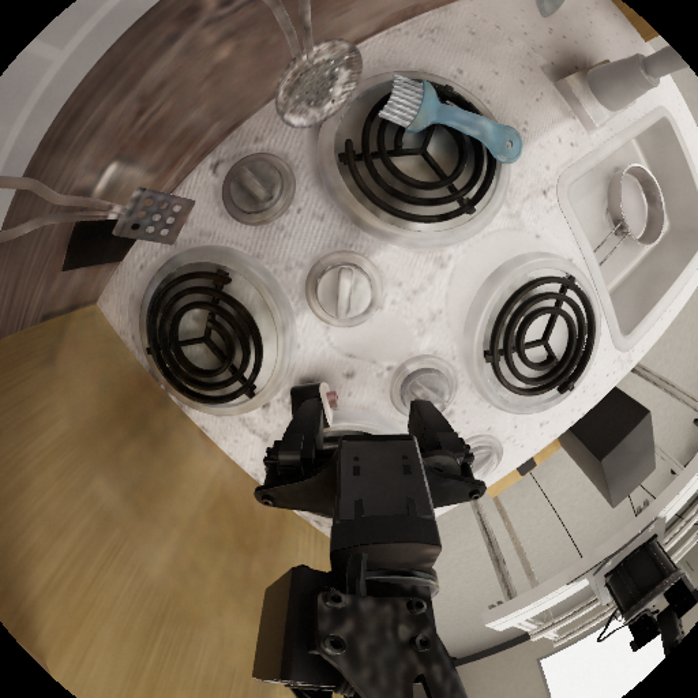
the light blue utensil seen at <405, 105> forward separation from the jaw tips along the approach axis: 2.0 in
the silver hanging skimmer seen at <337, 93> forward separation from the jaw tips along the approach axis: 0.4 in
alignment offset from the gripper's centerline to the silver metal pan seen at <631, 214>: right by 12.9 in, up by 6.2 in
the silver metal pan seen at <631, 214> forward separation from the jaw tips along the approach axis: 5.2 in
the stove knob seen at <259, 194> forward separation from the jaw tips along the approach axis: 2.1 in
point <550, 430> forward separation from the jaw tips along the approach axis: 1.6 in
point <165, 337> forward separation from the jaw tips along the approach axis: 1.8 in
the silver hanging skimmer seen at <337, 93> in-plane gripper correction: left by 0.6 in, up by 6.8 in
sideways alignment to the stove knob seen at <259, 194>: left by 2.6 in
